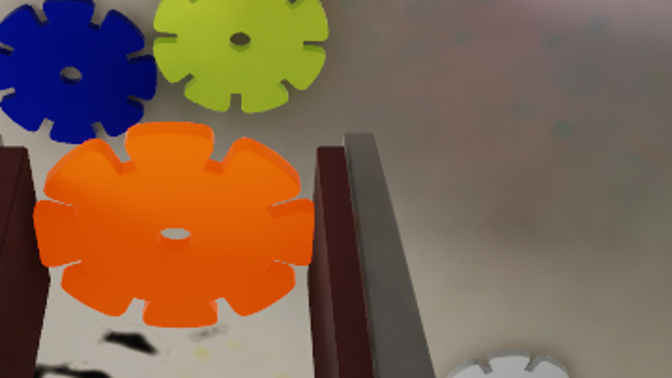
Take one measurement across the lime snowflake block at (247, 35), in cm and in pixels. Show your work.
Actual size ~ 2.8 cm
Endpoints: (178, 35), (327, 35)
Size in pixels = 327 - 178 = 149 px
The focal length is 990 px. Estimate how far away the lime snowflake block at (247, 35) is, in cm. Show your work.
Distance from the camera = focal length * actual size / size in pixels = 990 * 2.8 / 149 = 18.6 cm
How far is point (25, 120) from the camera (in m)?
0.20
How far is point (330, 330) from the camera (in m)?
0.10
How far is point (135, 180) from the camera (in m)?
0.11
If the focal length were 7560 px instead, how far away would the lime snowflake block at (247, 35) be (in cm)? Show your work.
Distance from the camera = focal length * actual size / size in pixels = 7560 * 2.8 / 149 = 142.1 cm
